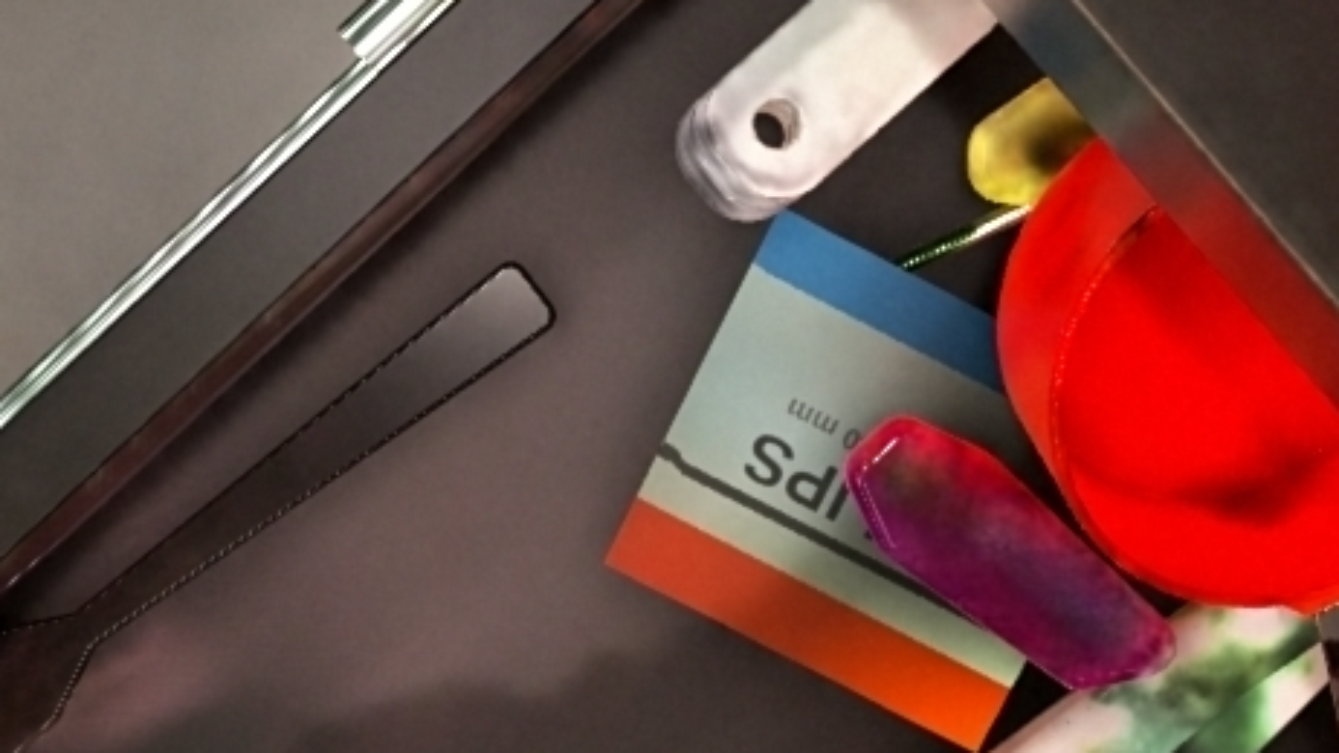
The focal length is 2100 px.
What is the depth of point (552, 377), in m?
0.36
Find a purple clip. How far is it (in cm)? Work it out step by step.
Location: (1073, 635)
Edges: (866, 437), (1123, 680)
Size in the image = sqrt((1123 - 866)**2 + (680 - 437)**2) = 354 px
Physical size ~ 5.6 cm
Depth = focal length * physical size / size in the image = 2100 * 5.6 / 354 = 33.2 cm
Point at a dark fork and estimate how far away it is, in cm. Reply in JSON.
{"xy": [497, 320], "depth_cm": 35.4}
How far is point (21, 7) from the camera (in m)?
1.04
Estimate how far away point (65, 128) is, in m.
1.05
